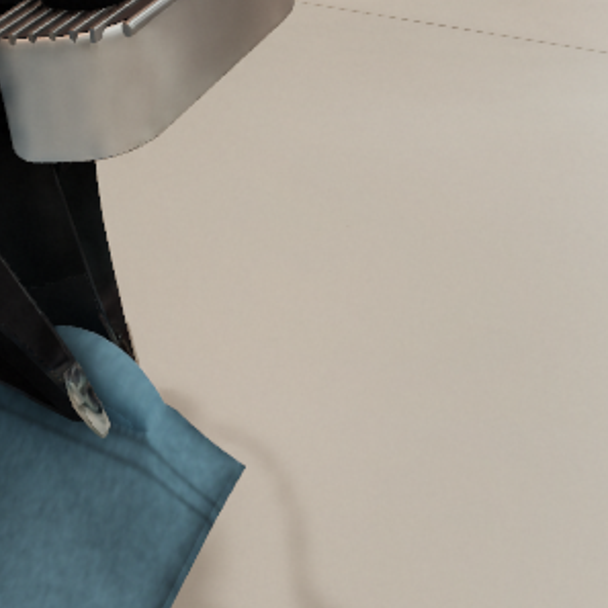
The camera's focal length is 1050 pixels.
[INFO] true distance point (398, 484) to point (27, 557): 0.14 m
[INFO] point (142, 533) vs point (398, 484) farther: point (398, 484)
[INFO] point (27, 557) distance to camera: 0.26 m
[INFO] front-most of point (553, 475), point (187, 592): point (187, 592)
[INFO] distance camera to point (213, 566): 0.32 m
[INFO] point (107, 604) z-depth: 0.25 m
